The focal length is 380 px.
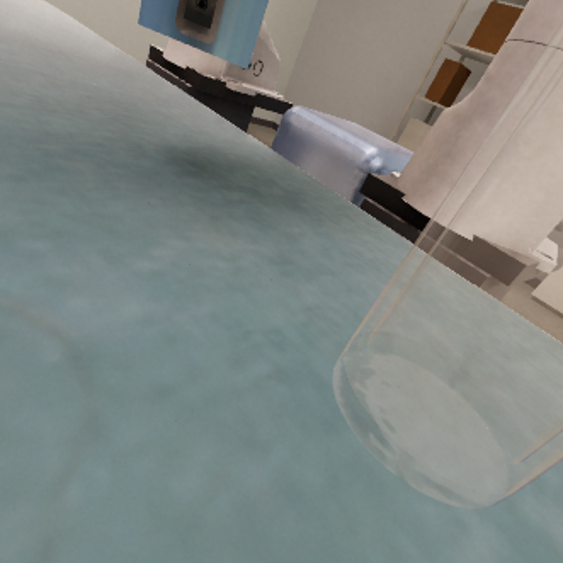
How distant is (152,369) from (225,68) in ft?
2.04

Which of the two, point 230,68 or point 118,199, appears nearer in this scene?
point 118,199

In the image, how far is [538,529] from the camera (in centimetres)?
11.6

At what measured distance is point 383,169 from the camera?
0.57m

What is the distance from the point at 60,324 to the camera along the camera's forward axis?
10.6 cm

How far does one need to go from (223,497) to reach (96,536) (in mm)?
28

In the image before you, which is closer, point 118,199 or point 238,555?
point 238,555

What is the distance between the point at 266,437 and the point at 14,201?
137mm

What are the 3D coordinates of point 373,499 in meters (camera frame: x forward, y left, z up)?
(0.100, -0.023, -0.059)

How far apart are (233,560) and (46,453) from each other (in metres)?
0.04

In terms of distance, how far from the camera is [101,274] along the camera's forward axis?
0.435ft

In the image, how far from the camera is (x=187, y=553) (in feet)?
0.23

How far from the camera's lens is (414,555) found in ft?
0.30

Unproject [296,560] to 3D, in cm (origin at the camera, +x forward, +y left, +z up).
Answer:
(7.8, -0.2, -6.1)

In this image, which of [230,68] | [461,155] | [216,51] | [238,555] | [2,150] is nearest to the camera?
[238,555]

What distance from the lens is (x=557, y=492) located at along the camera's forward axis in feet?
0.44

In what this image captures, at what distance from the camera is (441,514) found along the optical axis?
106 mm

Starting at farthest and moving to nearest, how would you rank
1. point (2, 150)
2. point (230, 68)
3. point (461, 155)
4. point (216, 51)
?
point (230, 68) > point (461, 155) > point (216, 51) > point (2, 150)

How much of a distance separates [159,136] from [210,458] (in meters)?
0.28

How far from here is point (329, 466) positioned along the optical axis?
0.339 ft

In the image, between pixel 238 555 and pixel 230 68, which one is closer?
pixel 238 555

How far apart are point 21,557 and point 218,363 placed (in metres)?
0.07

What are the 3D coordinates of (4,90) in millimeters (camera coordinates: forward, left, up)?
(254, 190, 127)
